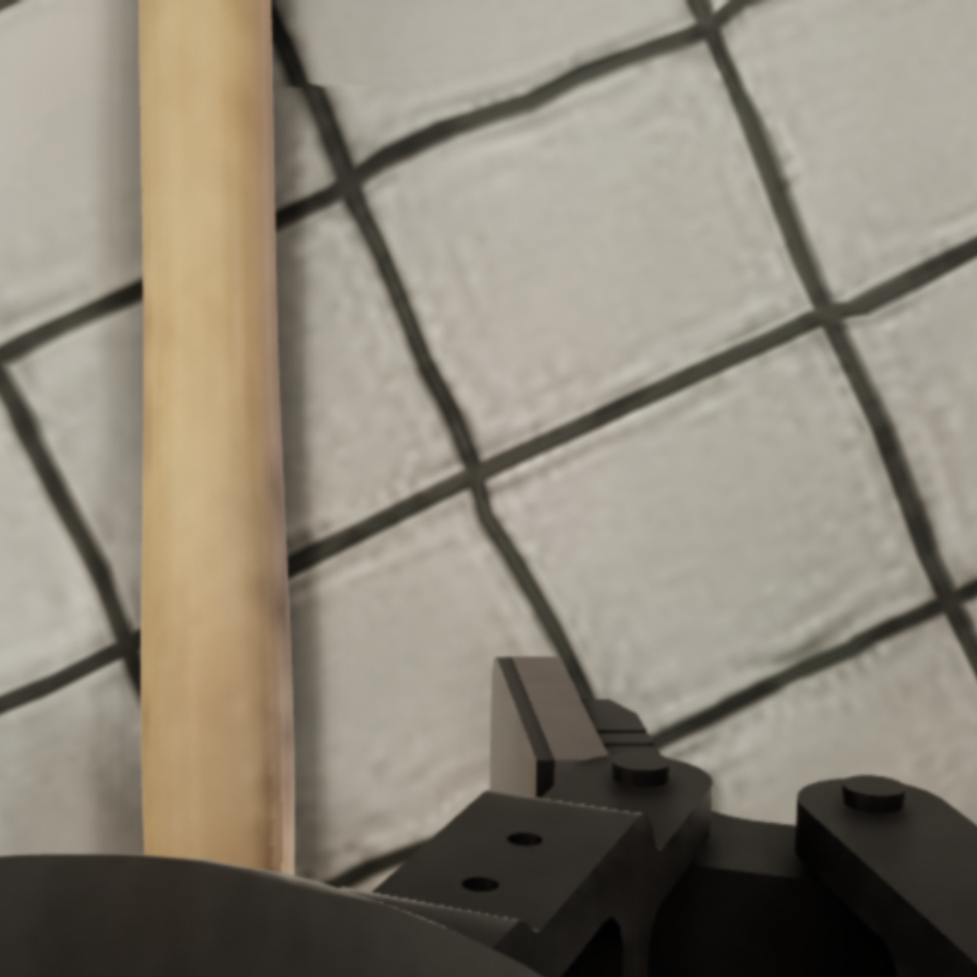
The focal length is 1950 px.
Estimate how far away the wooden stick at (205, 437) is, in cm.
22.9
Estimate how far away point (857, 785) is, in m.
0.159
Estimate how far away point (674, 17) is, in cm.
23.9
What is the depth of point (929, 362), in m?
0.240
